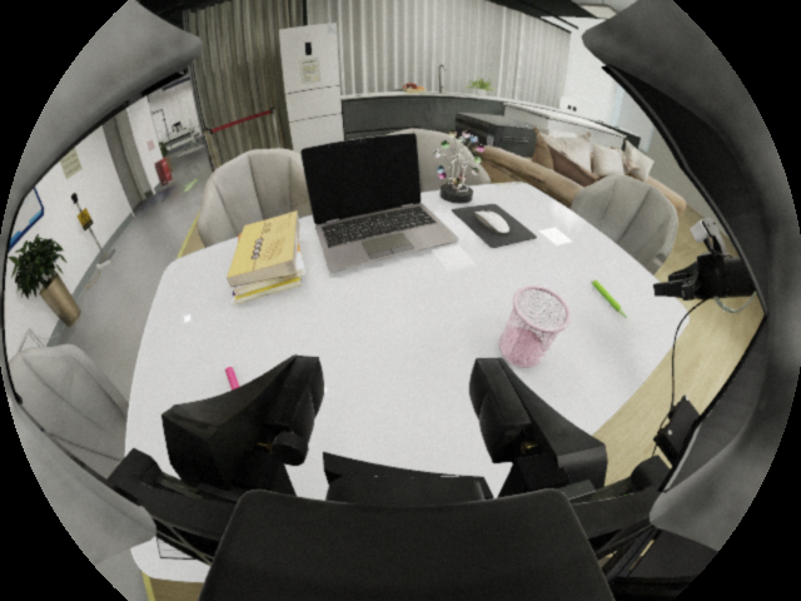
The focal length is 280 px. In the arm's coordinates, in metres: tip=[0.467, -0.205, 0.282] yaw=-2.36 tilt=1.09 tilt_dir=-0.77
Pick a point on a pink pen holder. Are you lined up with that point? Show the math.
Pink pen holder: pixel (510, 354)
Going straight down, the gripper lands at: (400, 470)
Gap right in the image ~ 0.163 m
Gap up in the image ~ 0.157 m
Image right, in the arm's axes = (cos(yaw), sin(yaw)) = (cos(-2.36), sin(-2.36)) = (-0.710, -0.704)
Image up, in the arm's axes = (-sin(yaw), cos(yaw)) = (0.704, -0.710)
Move = gap right * image right + gap up * image up = 0.163 * (-0.710, -0.704) + 0.157 * (0.704, -0.710) = (-0.005, -0.226) m
New position = tip + move = (0.467, -0.205) + (-0.005, -0.226) = (0.462, -0.431) m
Length of the move = sqrt((-0.005)**2 + (-0.226)**2) = 0.226 m
Lined up (within 0.02 m)? 0.226 >= 0.02, so no
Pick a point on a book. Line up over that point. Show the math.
Book: pixel (293, 283)
Going straight down, the gripper lands at: (400, 470)
Gap right in the image ~ -0.208 m
Gap up in the image ~ 0.321 m
Image right, in the arm's axes = (cos(yaw), sin(yaw)) = (cos(-2.36), sin(-2.36)) = (-0.710, -0.704)
Image up, in the arm's axes = (-sin(yaw), cos(yaw)) = (0.704, -0.710)
Move = gap right * image right + gap up * image up = -0.208 * (-0.710, -0.704) + 0.321 * (0.704, -0.710) = (0.374, -0.081) m
New position = tip + move = (0.467, -0.205) + (0.374, -0.081) = (0.841, -0.286) m
Length of the move = sqrt(0.374**2 + (-0.081)**2) = 0.383 m
Lined up already (within 0.02 m)? 0.383 >= 0.02, so no
